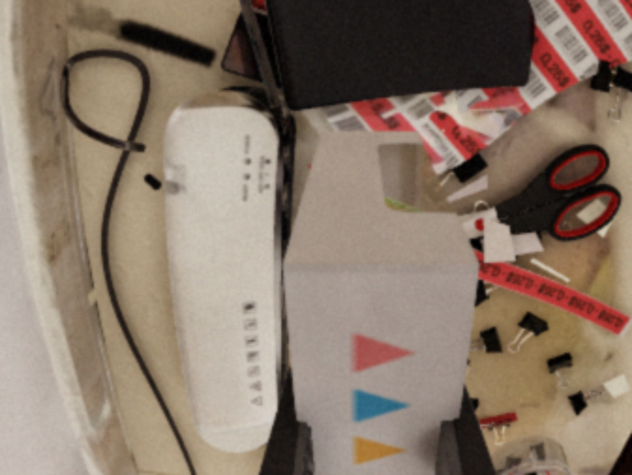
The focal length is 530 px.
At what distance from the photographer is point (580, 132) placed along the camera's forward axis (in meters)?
0.387

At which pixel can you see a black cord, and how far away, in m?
(102, 53), 0.376 m

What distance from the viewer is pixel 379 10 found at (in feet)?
1.052

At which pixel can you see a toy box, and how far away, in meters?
(402, 318), 0.121 meters

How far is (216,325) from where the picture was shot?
40.6cm

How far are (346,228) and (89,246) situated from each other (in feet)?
1.272

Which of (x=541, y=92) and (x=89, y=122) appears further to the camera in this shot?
(x=89, y=122)

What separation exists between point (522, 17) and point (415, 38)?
8.6 cm

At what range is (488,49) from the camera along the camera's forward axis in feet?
1.136

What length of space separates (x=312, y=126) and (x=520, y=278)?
0.217 meters

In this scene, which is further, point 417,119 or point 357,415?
point 417,119

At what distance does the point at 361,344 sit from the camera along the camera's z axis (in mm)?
124

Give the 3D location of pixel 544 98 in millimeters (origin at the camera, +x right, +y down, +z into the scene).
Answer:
(171, -111, 373)

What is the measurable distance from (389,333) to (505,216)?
1.031ft

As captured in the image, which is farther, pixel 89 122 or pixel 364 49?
pixel 89 122

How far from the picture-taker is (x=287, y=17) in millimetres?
310

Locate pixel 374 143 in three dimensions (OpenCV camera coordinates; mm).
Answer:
(24, -39, 218)

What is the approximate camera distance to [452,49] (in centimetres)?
34.1

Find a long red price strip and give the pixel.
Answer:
(509, 271)

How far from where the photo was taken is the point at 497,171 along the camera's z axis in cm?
40.7
